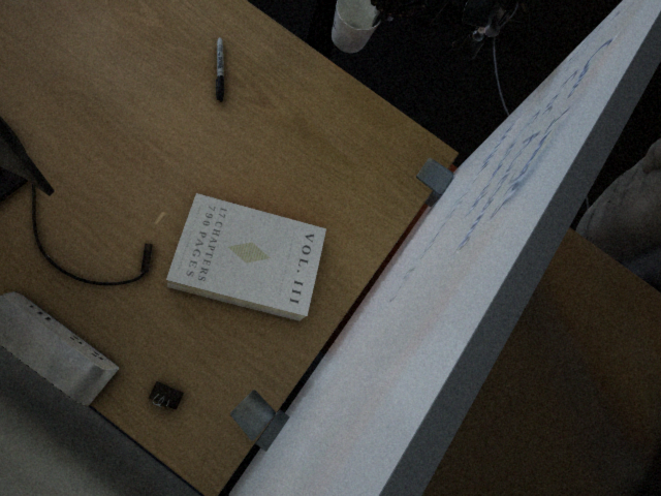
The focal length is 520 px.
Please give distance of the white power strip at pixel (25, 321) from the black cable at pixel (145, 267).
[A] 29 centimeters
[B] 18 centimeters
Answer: [B] 18 centimeters
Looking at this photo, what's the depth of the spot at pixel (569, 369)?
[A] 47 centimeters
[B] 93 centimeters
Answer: [B] 93 centimeters
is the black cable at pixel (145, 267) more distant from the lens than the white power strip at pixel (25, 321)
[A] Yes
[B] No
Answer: [A] Yes
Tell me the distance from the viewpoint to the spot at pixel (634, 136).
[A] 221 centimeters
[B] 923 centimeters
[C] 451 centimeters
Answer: [A] 221 centimeters
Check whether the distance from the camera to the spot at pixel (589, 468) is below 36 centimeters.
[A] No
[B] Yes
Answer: [A] No
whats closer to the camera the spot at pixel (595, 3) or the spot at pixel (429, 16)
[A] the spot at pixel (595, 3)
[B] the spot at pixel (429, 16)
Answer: [B] the spot at pixel (429, 16)
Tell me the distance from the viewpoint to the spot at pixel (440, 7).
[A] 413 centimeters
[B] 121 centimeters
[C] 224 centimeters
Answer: [B] 121 centimeters
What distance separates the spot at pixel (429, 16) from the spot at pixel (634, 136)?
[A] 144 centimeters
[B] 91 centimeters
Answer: [A] 144 centimeters
